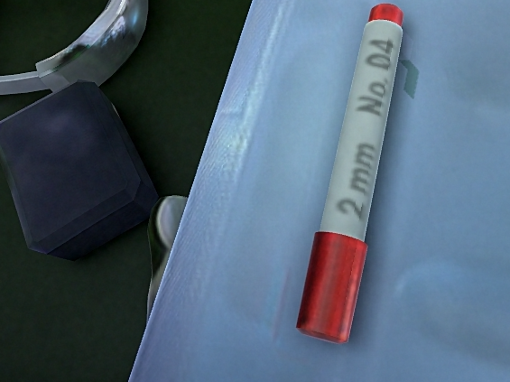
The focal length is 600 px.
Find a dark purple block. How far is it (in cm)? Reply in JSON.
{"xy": [67, 198], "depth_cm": 55.3}
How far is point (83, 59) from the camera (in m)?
0.630
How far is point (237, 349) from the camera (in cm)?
22.8
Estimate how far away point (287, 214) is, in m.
0.246
